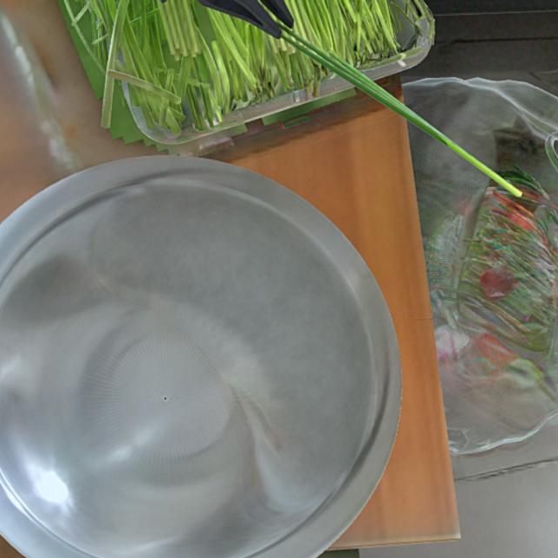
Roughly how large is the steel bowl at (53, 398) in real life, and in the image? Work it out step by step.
Actual size ≈ 34.3 cm
Edges: (6, 218), (331, 543)
Size in pixels = sqrt((331 - 6)^2 + (543 - 218)^2) = 460 px
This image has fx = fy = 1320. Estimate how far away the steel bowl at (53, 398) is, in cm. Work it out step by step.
Distance = focal length * actual size / size in pixels = 1320 * 34.3 / 460 = 98.4 cm
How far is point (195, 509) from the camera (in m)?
1.045
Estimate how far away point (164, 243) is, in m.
1.083
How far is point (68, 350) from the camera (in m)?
1.073
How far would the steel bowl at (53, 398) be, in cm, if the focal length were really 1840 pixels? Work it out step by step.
Distance = focal length * actual size / size in pixels = 1840 * 34.3 / 460 = 137.2 cm
